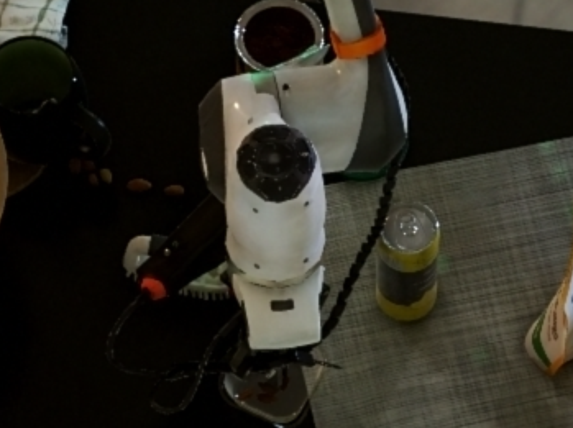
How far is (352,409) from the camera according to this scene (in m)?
4.003

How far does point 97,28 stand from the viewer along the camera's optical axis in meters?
4.194

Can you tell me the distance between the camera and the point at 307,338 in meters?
3.792

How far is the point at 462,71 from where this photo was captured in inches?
164.14

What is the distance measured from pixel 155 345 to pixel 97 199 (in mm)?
165

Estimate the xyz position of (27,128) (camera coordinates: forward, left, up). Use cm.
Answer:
(402.5, 24.2, 8.0)

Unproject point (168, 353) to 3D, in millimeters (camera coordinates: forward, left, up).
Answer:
(4033, 111, -131)

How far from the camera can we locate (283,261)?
12.371ft

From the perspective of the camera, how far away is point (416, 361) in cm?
402.5

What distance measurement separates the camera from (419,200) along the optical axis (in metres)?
4.103

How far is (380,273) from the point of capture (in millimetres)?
3982

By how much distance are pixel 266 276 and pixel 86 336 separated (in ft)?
1.026

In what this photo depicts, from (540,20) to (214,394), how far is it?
116.7 cm

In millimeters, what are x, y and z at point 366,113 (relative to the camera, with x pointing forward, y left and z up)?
(3778, -71, 88)

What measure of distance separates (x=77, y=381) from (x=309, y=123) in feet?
1.318

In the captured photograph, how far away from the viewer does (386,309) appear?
158.64 inches
